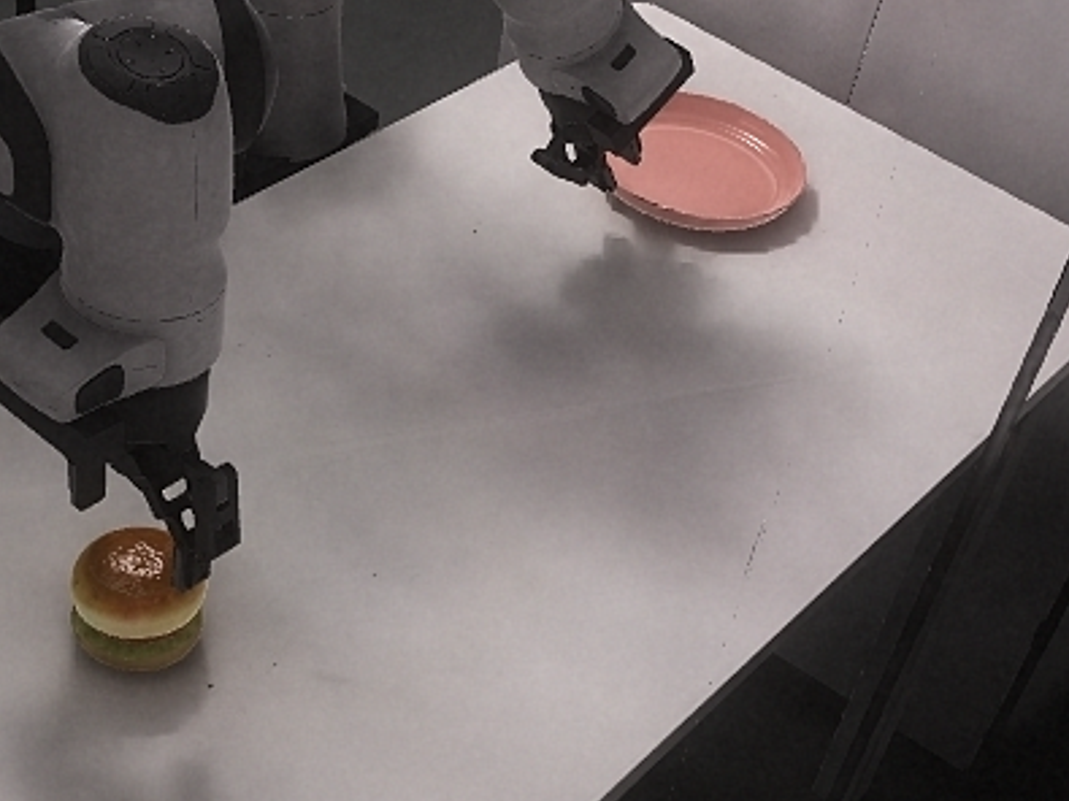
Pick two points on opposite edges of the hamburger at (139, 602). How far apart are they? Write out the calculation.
Physical span ~ 9.0 cm
Endpoints: (139, 528), (139, 670)
Span in the image = 670 - 528 = 142 px
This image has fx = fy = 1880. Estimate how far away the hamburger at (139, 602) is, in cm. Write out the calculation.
Depth = focal length * physical span / span in the image = 1880 * 9.0 / 142 = 119.2 cm
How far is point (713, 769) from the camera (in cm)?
219.5
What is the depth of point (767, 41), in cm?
188.1
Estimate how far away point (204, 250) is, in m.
0.969
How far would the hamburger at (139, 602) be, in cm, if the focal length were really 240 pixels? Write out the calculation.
Depth = focal length * physical span / span in the image = 240 * 9.0 / 142 = 15.2 cm
